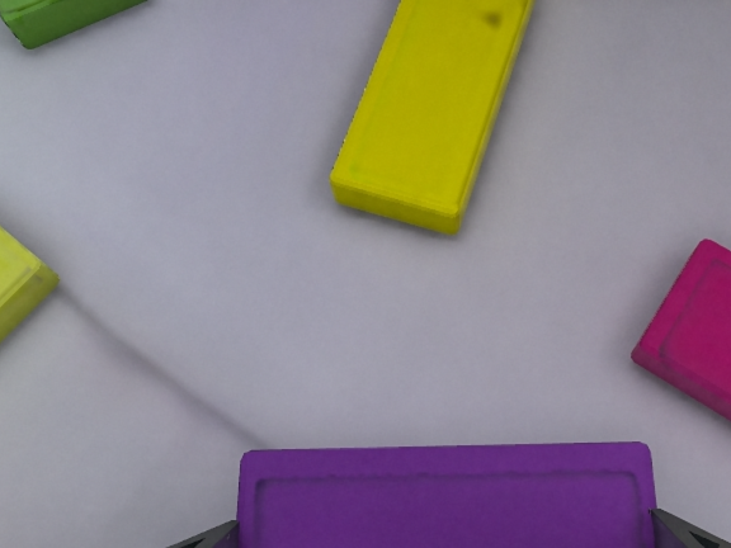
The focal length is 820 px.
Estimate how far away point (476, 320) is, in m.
0.182
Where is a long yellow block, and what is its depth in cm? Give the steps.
Pixel: (419, 80)
Edge pixels: (369, 79), (494, 121)
Span in pixels = √((494 − 369)² + (121 − 79)²) = 132 px
Physical span ≈ 3.1 cm
Depth = focal length × physical span ÷ span in pixels = 820 × 3.1 ÷ 132 = 19.3 cm
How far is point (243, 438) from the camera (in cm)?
17.3
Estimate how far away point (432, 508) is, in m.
0.117
